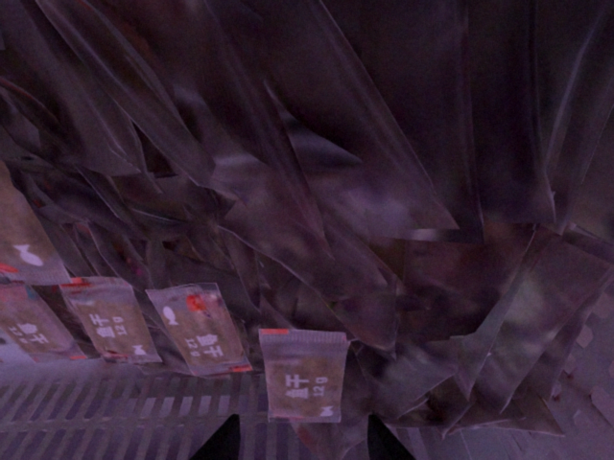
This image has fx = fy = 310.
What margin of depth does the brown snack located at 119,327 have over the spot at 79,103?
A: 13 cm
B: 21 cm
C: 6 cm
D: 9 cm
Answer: D: 9 cm
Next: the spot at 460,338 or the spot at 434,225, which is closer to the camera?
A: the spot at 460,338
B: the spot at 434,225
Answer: B: the spot at 434,225
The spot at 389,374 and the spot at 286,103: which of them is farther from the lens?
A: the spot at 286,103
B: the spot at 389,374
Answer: B: the spot at 389,374
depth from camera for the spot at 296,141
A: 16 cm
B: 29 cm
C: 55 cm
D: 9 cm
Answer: D: 9 cm
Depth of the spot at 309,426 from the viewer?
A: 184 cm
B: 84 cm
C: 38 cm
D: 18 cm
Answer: D: 18 cm
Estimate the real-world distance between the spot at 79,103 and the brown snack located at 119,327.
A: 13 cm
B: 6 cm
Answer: A: 13 cm
